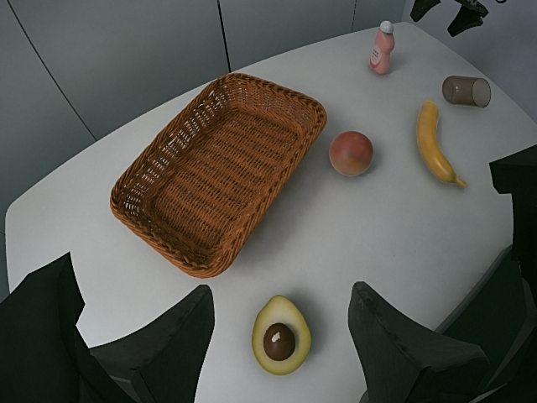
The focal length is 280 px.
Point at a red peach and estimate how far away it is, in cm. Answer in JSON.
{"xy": [346, 149], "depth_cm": 35.7}
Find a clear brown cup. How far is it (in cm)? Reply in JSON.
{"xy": [465, 86], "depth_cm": 41.8}
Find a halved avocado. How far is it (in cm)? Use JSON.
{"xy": [279, 325], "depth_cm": 27.0}
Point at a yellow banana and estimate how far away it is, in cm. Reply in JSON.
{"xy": [426, 146], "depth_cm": 38.1}
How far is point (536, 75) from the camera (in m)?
0.43
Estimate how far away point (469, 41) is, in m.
0.58
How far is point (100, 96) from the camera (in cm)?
50.6
